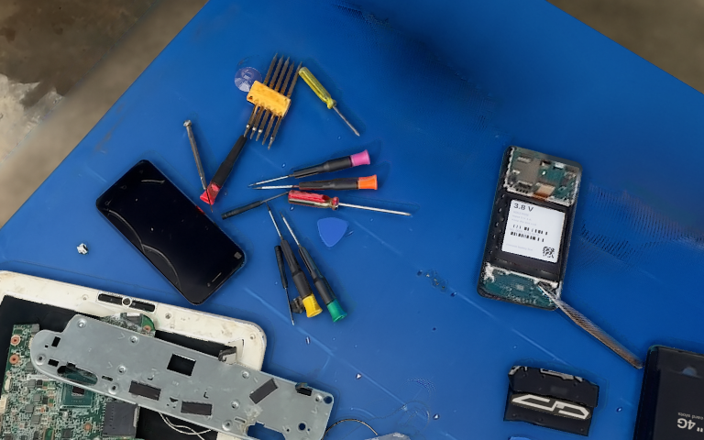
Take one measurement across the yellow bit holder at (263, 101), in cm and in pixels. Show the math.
Physical span ~ 4.4 cm
Opposite edges: (250, 89), (288, 107)
Span in the image = sqrt((288 - 250)**2 + (107 - 89)**2) = 42 px
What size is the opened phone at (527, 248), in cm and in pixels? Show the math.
Physical span ~ 16.0 cm
Opposite edges: (516, 304), (546, 154)
Span in the image = sqrt((546 - 516)**2 + (304 - 154)**2) = 153 px
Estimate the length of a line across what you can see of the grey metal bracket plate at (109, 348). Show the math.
Physical span ~ 27.2 cm
Opposite edges: (33, 338), (326, 426)
Span in the image = sqrt((326 - 33)**2 + (426 - 338)**2) = 306 px
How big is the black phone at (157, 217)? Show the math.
Physical span ~ 15.1 cm
Opposite edges: (119, 178), (224, 284)
Span in the image = sqrt((224 - 119)**2 + (284 - 178)**2) = 149 px
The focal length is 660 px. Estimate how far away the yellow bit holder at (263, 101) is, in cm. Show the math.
Distance from the camera = focal length * physical span / span in the image = 660 * 4.4 / 42 = 69.1 cm
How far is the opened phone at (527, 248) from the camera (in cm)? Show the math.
Distance from the camera = focal length * physical span / span in the image = 660 * 16.0 / 153 = 69.0 cm
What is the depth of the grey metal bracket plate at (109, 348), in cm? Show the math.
Distance from the camera = focal length * physical span / span in the image = 660 * 27.2 / 306 = 58.7 cm
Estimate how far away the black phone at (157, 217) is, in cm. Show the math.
Distance from the camera = focal length * physical span / span in the image = 660 * 15.1 / 149 = 66.9 cm
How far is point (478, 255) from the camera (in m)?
0.655
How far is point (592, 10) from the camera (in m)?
1.658
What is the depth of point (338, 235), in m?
0.654
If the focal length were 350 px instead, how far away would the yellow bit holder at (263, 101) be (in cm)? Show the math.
Distance from the camera = focal length * physical span / span in the image = 350 * 4.4 / 42 = 36.7 cm
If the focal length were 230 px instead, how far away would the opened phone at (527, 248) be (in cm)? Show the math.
Distance from the camera = focal length * physical span / span in the image = 230 * 16.0 / 153 = 24.1 cm
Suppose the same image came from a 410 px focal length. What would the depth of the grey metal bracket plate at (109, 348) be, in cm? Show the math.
Distance from the camera = focal length * physical span / span in the image = 410 * 27.2 / 306 = 36.4 cm
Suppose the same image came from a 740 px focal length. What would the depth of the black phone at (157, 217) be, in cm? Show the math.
Distance from the camera = focal length * physical span / span in the image = 740 * 15.1 / 149 = 75.0 cm
